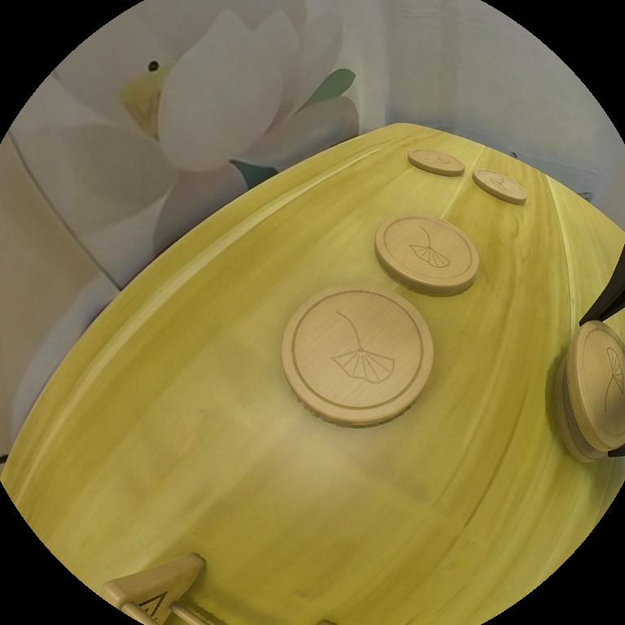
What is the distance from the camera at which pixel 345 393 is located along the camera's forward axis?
0.341 feet

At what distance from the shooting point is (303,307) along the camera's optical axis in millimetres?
132

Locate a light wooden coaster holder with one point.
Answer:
[195, 561]

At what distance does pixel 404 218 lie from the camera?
0.17 metres

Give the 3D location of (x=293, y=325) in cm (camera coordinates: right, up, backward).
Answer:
(-1.0, -0.7, -12.6)

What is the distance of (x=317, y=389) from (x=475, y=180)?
29.0 centimetres

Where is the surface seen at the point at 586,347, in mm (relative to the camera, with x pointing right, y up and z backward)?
(146, -18, -70)

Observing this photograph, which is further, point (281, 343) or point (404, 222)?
point (404, 222)

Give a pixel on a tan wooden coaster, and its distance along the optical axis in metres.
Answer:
(353, 373), 0.109 metres

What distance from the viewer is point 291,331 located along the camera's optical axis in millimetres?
124

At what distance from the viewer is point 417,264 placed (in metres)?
0.14

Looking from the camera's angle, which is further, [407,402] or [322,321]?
[322,321]

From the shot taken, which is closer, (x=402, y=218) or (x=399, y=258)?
(x=399, y=258)

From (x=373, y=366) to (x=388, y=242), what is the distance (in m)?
0.09

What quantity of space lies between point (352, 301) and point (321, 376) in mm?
45

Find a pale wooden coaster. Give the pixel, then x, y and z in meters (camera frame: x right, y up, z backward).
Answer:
(512, 194), at (0.229, 0.135, -0.191)

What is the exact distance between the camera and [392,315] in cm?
12.4

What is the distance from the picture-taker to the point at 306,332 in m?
0.12

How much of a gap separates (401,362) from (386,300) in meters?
0.04

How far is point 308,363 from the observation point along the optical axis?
11.4 cm
